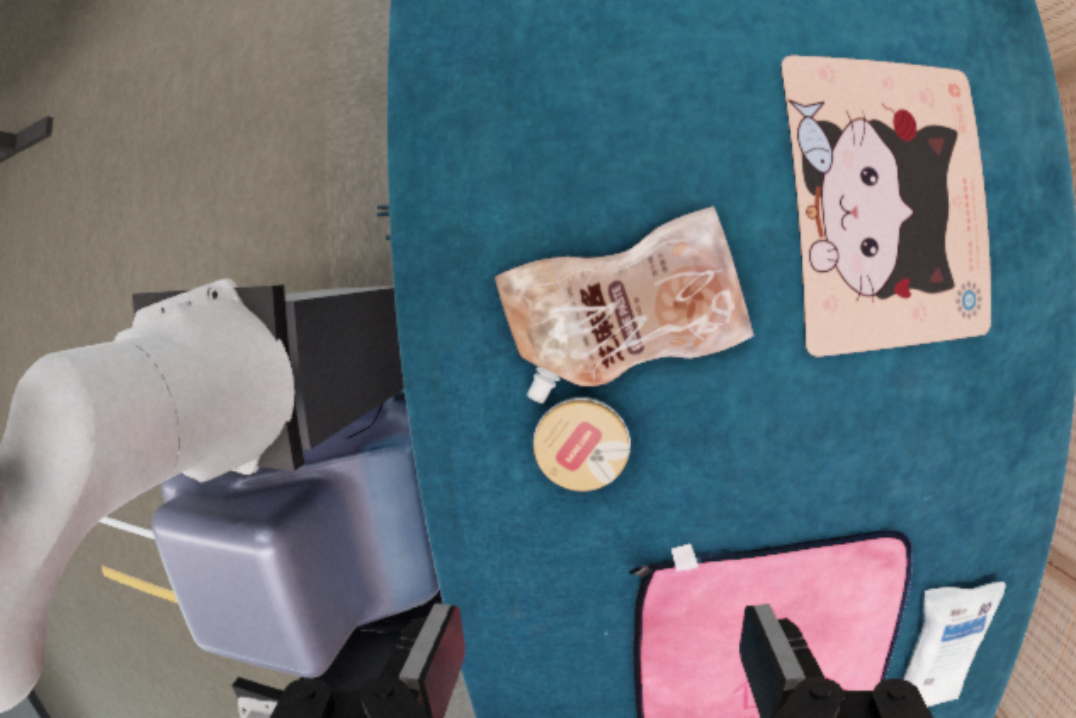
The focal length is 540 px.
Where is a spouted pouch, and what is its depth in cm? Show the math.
Pixel: (541, 307)
Endpoints: (515, 340), (735, 272)
Apparent size = sqrt((735 - 515)^2 + (340 - 272)^2) = 230 px
Physical size: about 17.9 cm
Distance from the camera = focal length * physical size / apparent size = 540 * 17.9 / 230 = 42.0 cm
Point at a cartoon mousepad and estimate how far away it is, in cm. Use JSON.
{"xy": [889, 233], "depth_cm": 42.2}
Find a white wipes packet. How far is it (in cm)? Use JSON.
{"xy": [954, 632], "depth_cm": 41.7}
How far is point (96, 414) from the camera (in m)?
0.21
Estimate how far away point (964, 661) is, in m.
0.42
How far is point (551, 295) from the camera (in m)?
0.41
